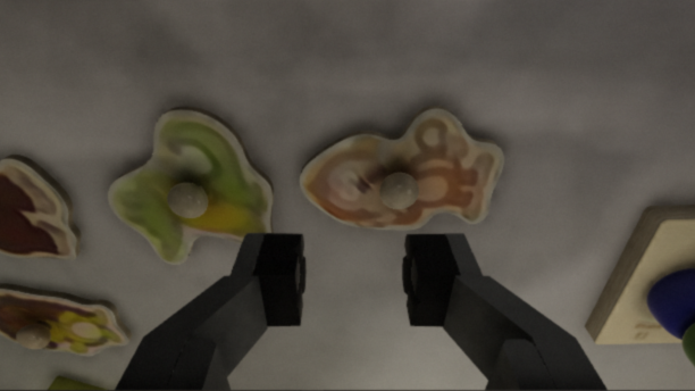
How far is point <203, 367> from me, looking through this camera? Use cm. Round it.
6

Which one is more distant from the lens: point <222, 282> or point <672, 240>?
point <672, 240>

does point <517, 268> sit further than 6 cm away from the lens
Yes.

Any idea how far point <672, 240> is from point <433, 366>? Use cm. Round it.
12

Straight-line distance, point <203, 367> to point <222, 282>? Use cm. Round it.
2

